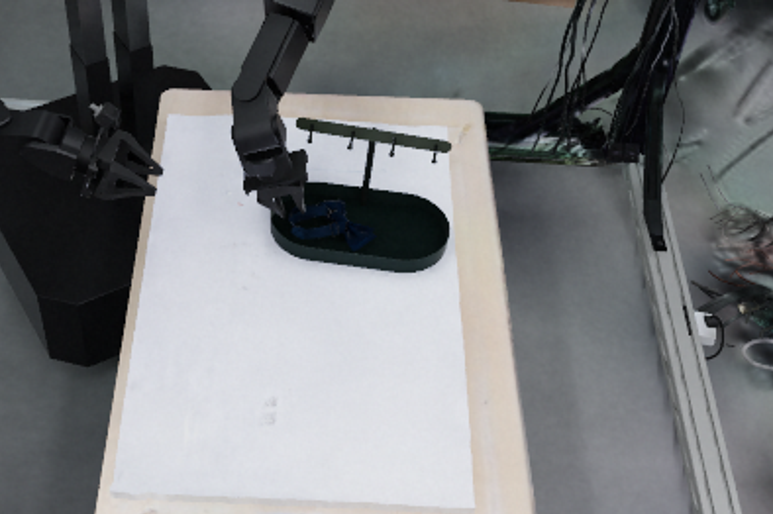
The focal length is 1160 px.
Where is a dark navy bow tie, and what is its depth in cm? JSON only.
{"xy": [358, 242], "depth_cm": 189.3}
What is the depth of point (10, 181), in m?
2.550
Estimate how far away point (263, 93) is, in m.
1.745
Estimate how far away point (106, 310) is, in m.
2.385
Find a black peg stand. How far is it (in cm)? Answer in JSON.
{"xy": [414, 240], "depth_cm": 191.5}
